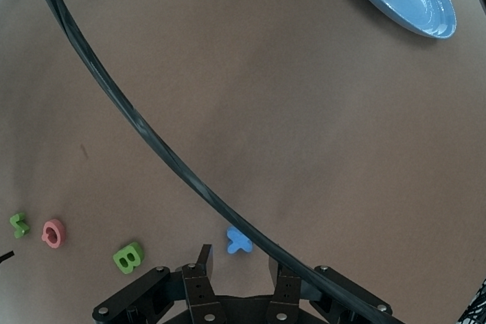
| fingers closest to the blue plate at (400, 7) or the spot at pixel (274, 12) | The spot at pixel (274, 12) |
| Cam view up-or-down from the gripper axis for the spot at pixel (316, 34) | Up |
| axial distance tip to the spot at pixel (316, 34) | 37mm |
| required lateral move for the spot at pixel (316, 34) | Right |
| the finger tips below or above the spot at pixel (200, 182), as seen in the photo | Below |
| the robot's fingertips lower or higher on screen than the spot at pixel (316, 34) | Lower |
